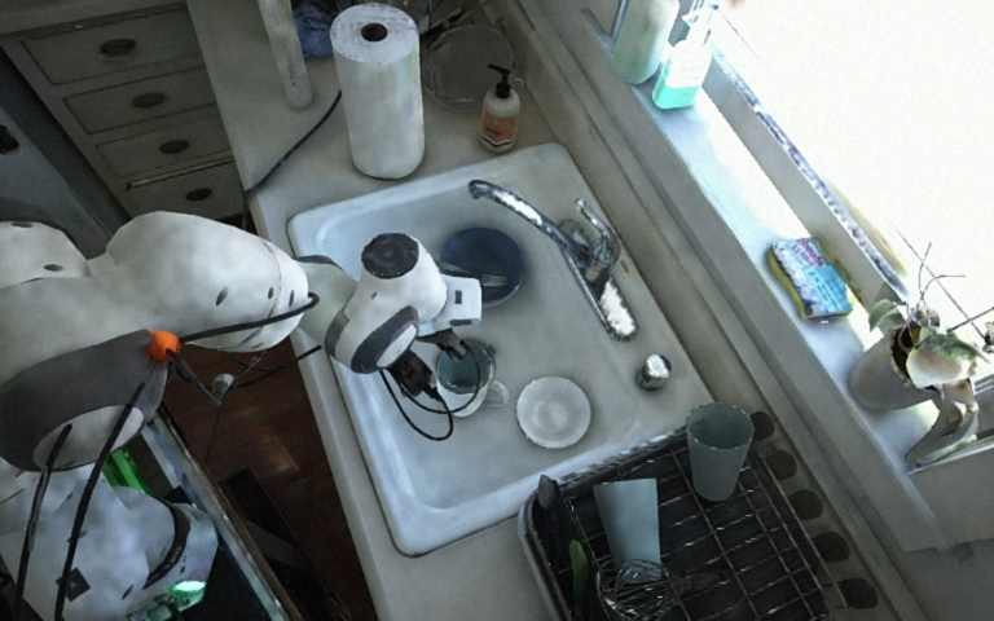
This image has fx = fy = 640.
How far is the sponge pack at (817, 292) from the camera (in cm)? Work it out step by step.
Physical span ≈ 13.5 cm
Opposite edges: (786, 238), (837, 325)
Span in the image = sqrt((837 - 786)^2 + (325 - 238)^2) = 101 px
Depth = focal length * physical span / span in the image = 640 * 13.5 / 101 = 85.5 cm
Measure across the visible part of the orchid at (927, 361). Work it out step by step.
Physical span ≈ 16.1 cm
Opposite edges: (872, 308), (978, 410)
Span in the image = sqrt((978 - 872)^2 + (410 - 308)^2) = 147 px
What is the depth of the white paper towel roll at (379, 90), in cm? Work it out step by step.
Physical span ≈ 12.9 cm
Opposite edges: (343, 97), (420, 83)
Span in the image = sqrt((420 - 343)^2 + (97 - 83)^2) = 78 px
Depth = focal length * physical span / span in the image = 640 * 12.9 / 78 = 105.8 cm
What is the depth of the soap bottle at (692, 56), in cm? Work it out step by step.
Physical span ≈ 5.6 cm
Opposite edges: (673, 48), (709, 63)
Span in the image = sqrt((709 - 673)^2 + (63 - 48)^2) = 39 px
Depth = focal length * physical span / span in the image = 640 * 5.6 / 39 = 91.9 cm
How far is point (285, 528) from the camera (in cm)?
170.5
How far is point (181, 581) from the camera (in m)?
0.899
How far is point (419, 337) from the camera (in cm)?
93.5
